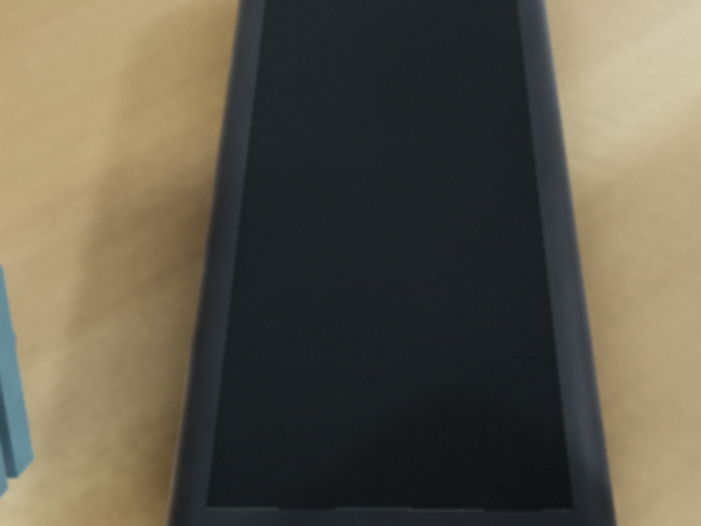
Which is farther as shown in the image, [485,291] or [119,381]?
[119,381]

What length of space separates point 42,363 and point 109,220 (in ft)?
0.103

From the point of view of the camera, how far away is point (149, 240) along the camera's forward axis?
0.485 ft

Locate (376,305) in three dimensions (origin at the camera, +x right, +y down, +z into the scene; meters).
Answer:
(0.004, 0.006, 0.110)

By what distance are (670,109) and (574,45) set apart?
26mm

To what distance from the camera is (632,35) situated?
16.7 cm

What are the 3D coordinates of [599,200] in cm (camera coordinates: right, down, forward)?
(5.0, -1.2, 14.6)

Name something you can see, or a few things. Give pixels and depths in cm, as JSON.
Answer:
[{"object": "black handheld scanner", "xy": [313, 457], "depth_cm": 10.0}]

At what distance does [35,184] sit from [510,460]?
0.113 m

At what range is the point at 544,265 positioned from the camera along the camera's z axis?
0.367 ft

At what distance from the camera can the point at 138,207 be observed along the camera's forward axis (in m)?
0.152

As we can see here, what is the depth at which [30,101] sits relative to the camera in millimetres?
168

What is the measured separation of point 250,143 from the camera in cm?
12.7

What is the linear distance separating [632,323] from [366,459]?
0.062m

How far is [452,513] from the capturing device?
9.5cm

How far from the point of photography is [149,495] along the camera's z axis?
0.405 ft
